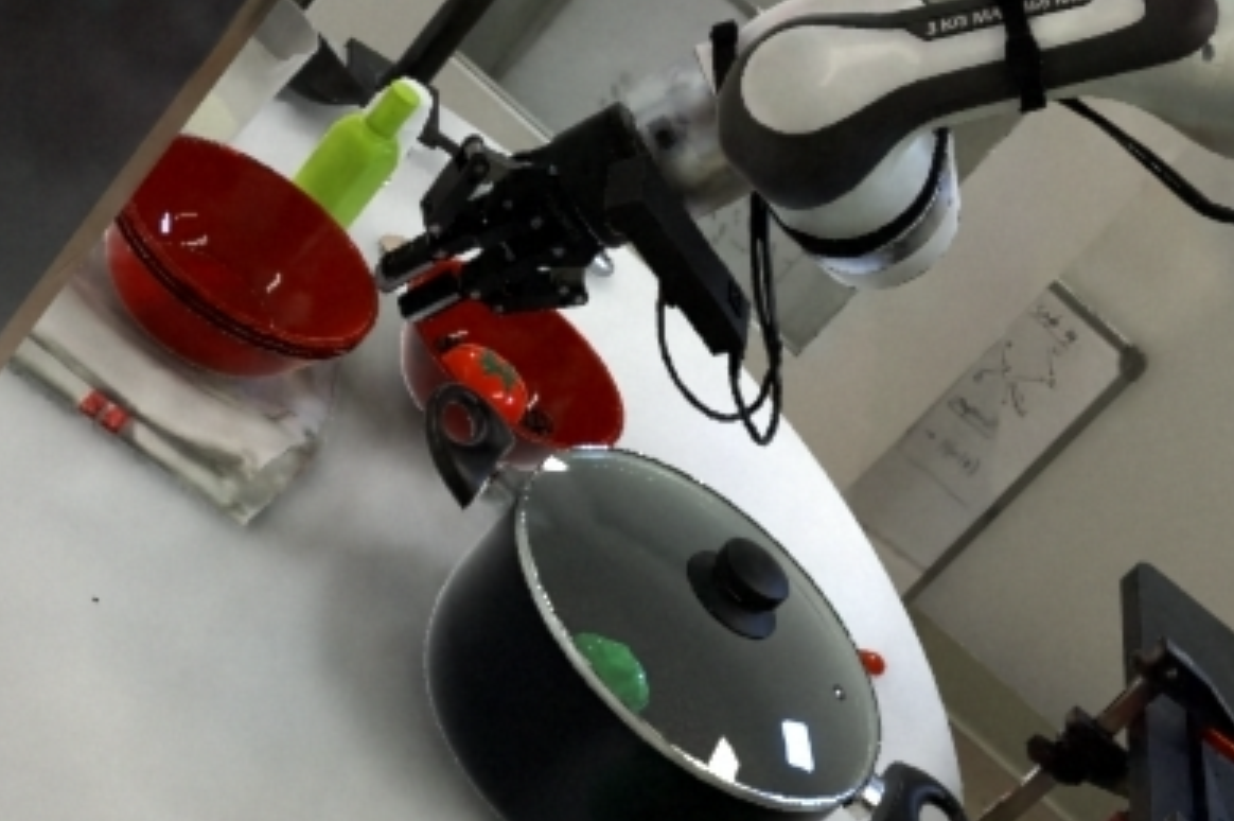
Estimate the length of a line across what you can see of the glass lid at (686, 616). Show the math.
Physical size ≈ 24.3 cm
Endpoints: (537, 467), (858, 788)
Size in pixels = √((858 - 537)² + (788 - 467)²) = 454 px
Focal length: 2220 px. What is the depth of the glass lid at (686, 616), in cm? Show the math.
Distance from the camera = focal length · physical size / size in pixels = 2220 · 24.3 / 454 = 118.8 cm
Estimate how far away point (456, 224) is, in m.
1.281
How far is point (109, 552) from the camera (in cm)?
108.7
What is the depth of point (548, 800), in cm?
112.1
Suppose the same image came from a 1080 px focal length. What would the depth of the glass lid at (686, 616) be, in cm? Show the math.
Distance from the camera = focal length · physical size / size in pixels = 1080 · 24.3 / 454 = 57.8 cm
